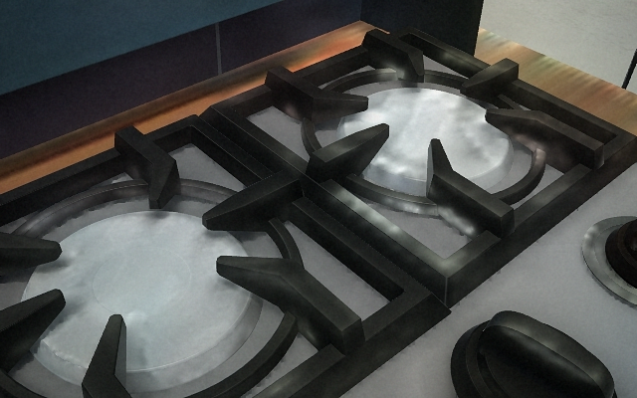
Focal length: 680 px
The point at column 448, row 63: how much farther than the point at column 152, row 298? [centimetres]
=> Relative to the camera, the point at column 448, row 63 is deeper than the point at column 152, row 298 by 13.5cm.
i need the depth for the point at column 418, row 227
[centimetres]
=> The distance from the camera to the point at column 418, row 227 comes out to 25.8cm.
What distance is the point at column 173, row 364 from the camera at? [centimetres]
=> The photo places the point at column 173, row 364 at a depth of 19.9cm.
